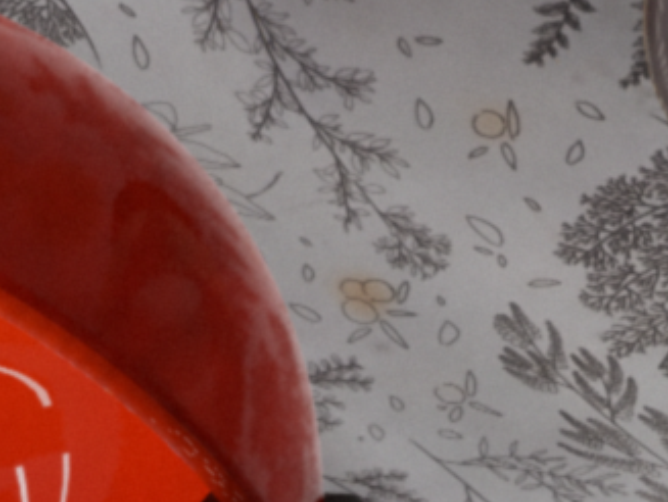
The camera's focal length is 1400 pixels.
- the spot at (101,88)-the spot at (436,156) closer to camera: the spot at (101,88)
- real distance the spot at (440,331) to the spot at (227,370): 0.237m
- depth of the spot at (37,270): 0.104m
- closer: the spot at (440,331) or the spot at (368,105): the spot at (368,105)
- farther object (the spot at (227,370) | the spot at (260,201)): the spot at (260,201)
